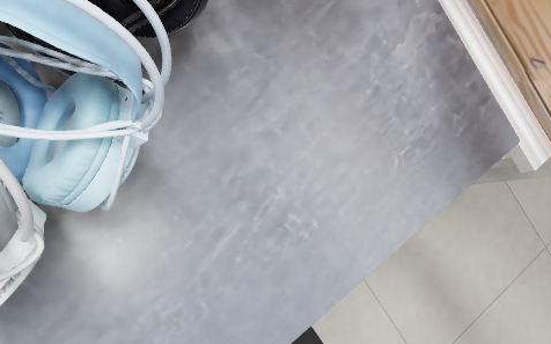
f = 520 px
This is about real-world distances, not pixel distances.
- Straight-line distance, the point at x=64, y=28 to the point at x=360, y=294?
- around 1.32 m
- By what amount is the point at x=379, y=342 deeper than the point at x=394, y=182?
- around 0.80 m
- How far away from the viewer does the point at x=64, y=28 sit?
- around 0.26 m
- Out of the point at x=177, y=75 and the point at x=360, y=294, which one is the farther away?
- the point at x=360, y=294
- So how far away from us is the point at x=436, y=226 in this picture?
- around 1.57 m
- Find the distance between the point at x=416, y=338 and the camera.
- around 1.51 m
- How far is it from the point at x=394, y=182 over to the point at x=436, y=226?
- around 0.97 m
